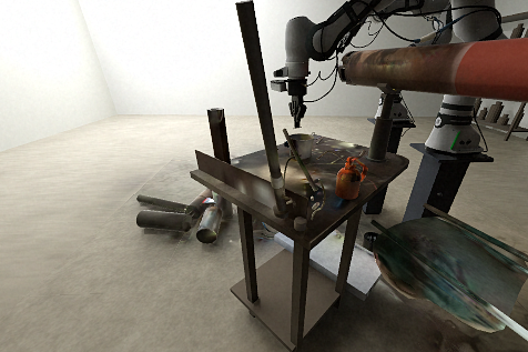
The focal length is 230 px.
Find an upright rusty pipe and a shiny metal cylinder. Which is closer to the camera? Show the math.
Upright rusty pipe: at (220, 118), depth: about 74.4 cm
Shiny metal cylinder: at (212, 229), depth: about 149.4 cm
Depths: 74.4 < 149.4
Answer: upright rusty pipe
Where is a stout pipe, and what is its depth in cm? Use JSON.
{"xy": [144, 221], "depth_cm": 159.6}
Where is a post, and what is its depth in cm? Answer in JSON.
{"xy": [272, 154], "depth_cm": 46.8}
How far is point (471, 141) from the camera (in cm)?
95.5
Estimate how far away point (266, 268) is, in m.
1.226
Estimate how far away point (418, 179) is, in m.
1.155
